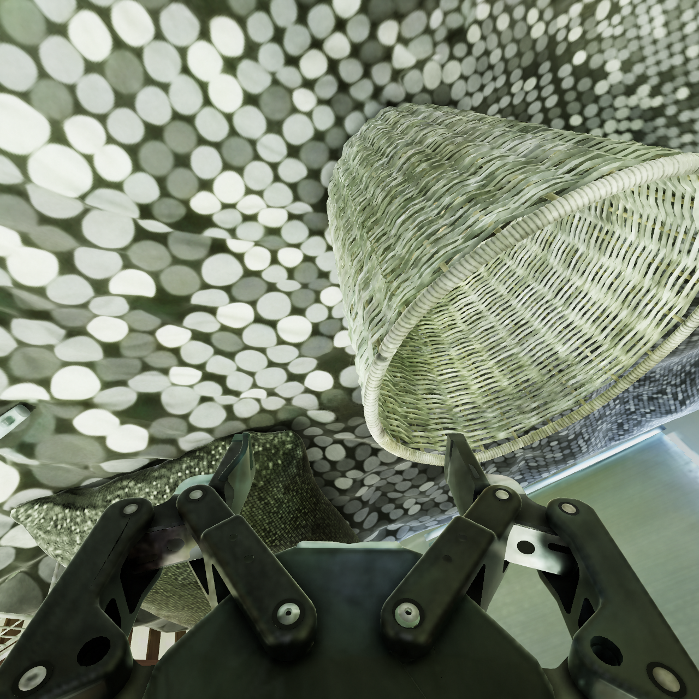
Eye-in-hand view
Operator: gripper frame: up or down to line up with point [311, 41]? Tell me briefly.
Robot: It's up in the gripper's frame.
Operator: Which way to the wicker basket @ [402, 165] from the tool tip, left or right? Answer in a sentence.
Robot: To center on the wicker basket, the arm must translate right.
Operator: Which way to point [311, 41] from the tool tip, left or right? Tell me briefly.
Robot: To center on point [311, 41], the arm must translate left.
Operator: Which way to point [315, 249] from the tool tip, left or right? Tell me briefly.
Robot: To center on point [315, 249], the arm must translate left.
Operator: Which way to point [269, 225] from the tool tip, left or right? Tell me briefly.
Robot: To center on point [269, 225], the arm must translate left.
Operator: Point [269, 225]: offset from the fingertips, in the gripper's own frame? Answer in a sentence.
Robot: Go 9.1 cm to the left, 9.2 cm up and 29.8 cm forward.
